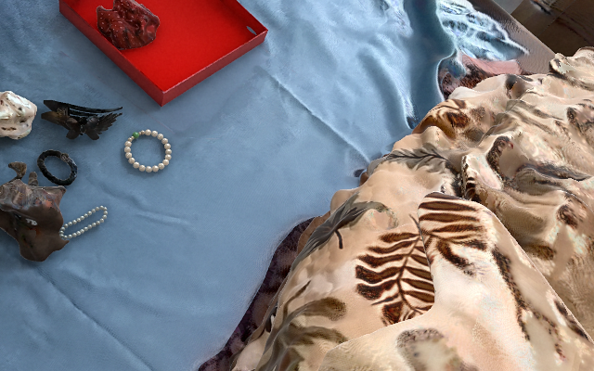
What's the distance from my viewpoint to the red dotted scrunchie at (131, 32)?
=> 0.922 meters
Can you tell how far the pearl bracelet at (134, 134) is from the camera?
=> 0.872 meters
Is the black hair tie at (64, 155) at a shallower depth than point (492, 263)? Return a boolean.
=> false
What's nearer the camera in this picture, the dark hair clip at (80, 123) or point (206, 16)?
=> the dark hair clip at (80, 123)
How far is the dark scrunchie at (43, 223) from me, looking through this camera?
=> 0.743 meters
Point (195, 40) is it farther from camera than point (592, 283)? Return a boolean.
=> true
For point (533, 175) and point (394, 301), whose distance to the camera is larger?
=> point (533, 175)
